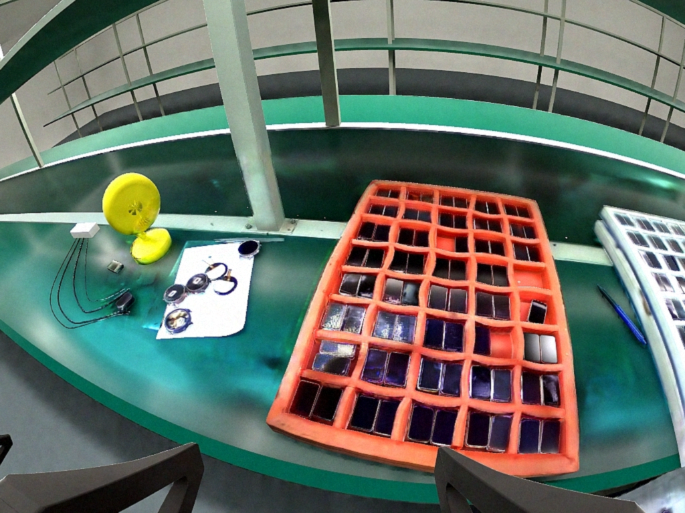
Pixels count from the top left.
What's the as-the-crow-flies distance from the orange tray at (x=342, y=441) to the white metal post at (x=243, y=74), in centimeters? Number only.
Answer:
48.3
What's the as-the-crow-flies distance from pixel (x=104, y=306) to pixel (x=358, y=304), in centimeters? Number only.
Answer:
47.6
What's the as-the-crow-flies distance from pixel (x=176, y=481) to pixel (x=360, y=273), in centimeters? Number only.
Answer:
38.9
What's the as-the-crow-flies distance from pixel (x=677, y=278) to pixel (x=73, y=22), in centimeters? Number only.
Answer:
150.2
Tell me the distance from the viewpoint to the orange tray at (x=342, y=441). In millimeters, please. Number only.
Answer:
283
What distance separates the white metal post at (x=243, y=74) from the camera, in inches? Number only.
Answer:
15.4
